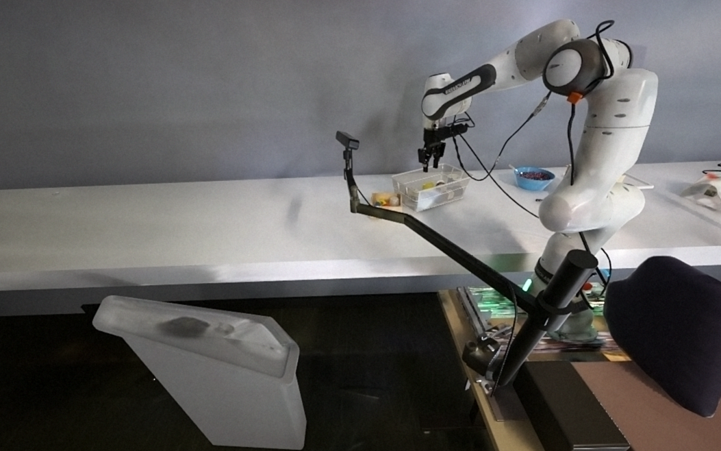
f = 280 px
I want to know how far the spot at (220,351) is from the camera. [metres] Number only. -> 0.98
I want to know how far the clear plastic bin seen at (428,198) is from the camera. [metres] Number only. -> 1.22
I want to know how far the white plastic bag seen at (711,194) is from the camera. [metres] Number only. -> 1.21
I want to know how far the grey tub seen at (196,362) is from the camera. [metres] Number only. -> 0.97
